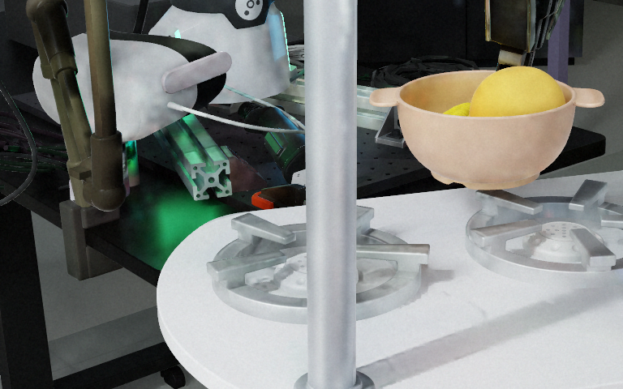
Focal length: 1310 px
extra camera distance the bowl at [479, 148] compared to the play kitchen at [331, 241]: 18.7 centimeters
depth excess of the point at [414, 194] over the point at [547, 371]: 25.5 centimeters
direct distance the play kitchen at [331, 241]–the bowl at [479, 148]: 21.7 centimeters
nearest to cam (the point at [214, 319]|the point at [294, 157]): the point at [214, 319]
